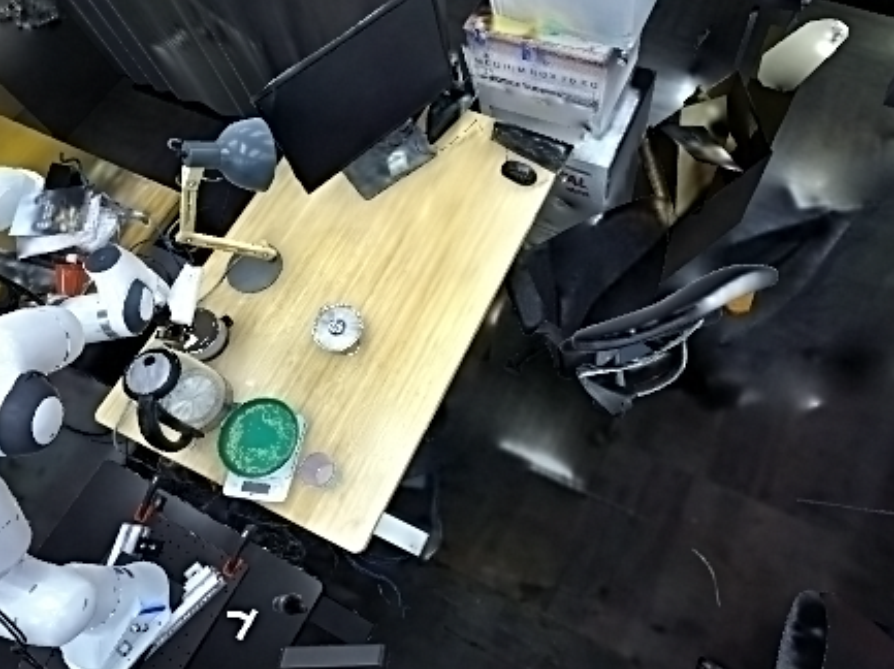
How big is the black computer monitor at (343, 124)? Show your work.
True size ≈ 50.2 cm
Endpoints: (287, 162), (445, 56)
Size in the image = √((445 − 287)² + (162 − 56)²) = 190 px
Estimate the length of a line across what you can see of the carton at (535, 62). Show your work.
True size ≈ 49.8 cm
Endpoints: (469, 43), (623, 87)
Size in the image = √((623 − 469)² + (87 − 43)²) = 160 px
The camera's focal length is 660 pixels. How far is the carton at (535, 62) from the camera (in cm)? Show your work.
Distance = focal length × true size ÷ size in the image = 660 × 49.8 ÷ 160 = 205.4 cm
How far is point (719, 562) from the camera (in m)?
2.12
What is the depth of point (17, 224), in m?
1.88
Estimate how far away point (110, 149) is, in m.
2.97
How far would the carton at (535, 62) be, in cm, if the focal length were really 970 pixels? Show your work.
Distance = focal length × true size ÷ size in the image = 970 × 49.8 ÷ 160 = 301.9 cm
